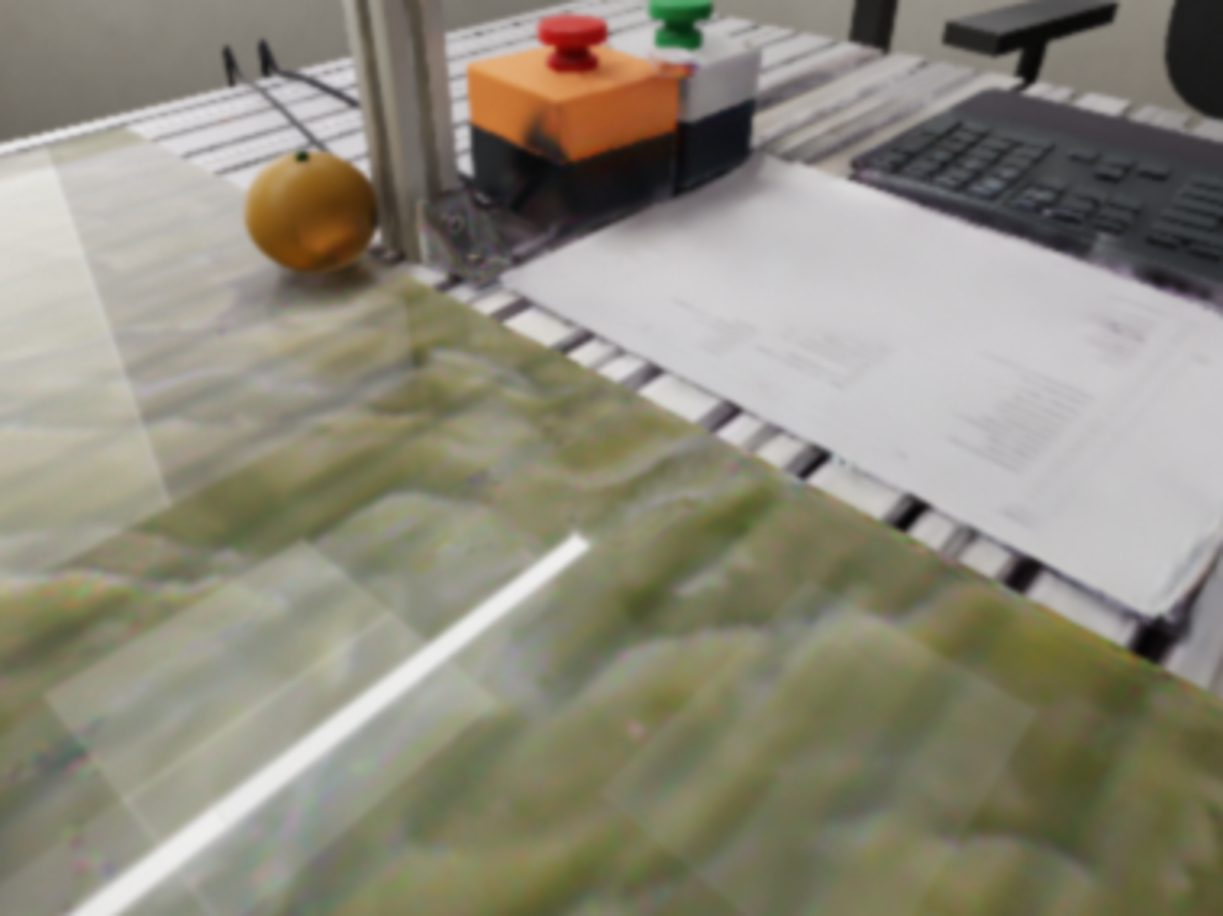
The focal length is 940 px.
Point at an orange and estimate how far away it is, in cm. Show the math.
Position in the image: (292, 208)
Edges: (264, 166), (356, 257)
Span in pixels = √((356 − 264)² + (257 − 166)²) = 129 px
Real span ≈ 5.6 cm
Depth = focal length × real span / span in pixels = 940 × 5.6 / 129 = 40.8 cm
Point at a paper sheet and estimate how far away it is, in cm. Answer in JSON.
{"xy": [950, 317], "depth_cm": 41.7}
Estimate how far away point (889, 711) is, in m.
0.254
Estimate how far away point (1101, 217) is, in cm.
47.1
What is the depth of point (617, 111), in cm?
47.5
